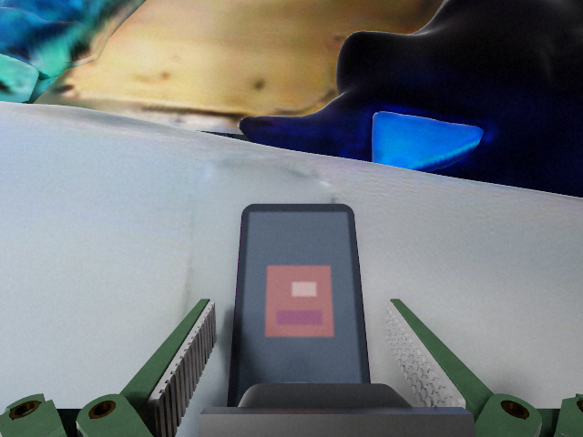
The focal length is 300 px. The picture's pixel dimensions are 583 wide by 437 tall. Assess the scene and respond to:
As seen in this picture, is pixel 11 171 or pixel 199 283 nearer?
pixel 199 283

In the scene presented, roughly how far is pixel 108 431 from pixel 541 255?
0.259 metres

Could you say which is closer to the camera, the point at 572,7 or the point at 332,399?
the point at 332,399

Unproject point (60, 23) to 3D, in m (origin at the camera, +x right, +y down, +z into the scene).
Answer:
(-0.498, -0.421, 0.649)

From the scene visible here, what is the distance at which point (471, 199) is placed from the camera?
228mm

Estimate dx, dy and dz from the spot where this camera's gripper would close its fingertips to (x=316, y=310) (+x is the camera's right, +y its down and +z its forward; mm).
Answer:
(10, 2, 2)

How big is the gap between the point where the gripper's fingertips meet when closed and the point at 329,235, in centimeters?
4.9

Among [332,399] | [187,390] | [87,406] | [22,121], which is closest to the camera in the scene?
[332,399]

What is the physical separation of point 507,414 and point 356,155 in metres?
0.364

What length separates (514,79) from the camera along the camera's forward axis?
378 mm

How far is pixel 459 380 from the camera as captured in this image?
95mm

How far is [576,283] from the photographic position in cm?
20.2

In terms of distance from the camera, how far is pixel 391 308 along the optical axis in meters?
0.147

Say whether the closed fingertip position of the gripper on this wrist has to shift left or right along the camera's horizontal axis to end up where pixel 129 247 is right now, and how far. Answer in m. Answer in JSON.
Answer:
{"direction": "left", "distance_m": 0.108}

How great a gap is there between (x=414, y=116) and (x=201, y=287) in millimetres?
350

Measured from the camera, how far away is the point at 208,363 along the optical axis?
0.548ft

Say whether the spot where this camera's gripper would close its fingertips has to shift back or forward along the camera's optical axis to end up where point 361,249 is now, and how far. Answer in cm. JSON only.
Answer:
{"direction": "forward", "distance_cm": 2.0}

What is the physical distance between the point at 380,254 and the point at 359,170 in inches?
3.12

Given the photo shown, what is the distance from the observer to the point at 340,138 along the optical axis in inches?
16.57

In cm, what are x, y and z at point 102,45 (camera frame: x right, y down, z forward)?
(-43.7, -40.1, 69.6)

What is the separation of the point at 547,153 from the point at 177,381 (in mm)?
426

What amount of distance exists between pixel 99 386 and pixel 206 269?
0.081 meters

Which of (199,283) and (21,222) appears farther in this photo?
(21,222)

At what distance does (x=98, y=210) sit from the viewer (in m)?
0.206

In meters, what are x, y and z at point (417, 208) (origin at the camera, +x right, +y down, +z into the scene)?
(0.089, -0.007, 0.213)

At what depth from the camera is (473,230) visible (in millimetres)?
216

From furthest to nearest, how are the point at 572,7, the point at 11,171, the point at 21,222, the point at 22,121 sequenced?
the point at 572,7 > the point at 22,121 > the point at 11,171 > the point at 21,222
